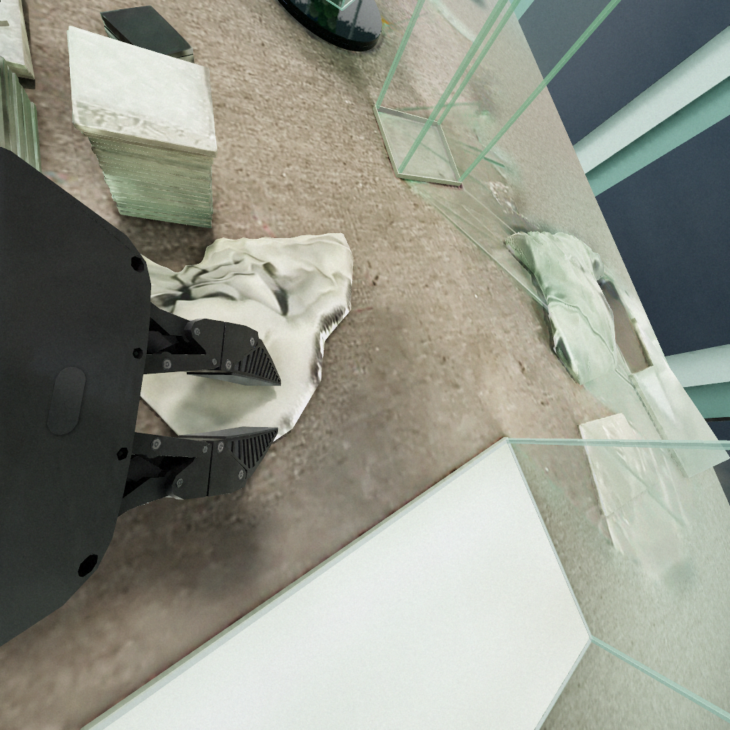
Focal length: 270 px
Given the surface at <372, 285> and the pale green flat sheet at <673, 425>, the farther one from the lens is the pale green flat sheet at <673, 425>.
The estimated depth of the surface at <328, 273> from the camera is 27.6 cm.
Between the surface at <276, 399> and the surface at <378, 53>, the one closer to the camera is the surface at <276, 399>.
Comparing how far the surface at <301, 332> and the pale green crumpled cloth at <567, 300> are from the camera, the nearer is the surface at <301, 332>.
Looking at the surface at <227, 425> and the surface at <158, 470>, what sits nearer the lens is the surface at <158, 470>.
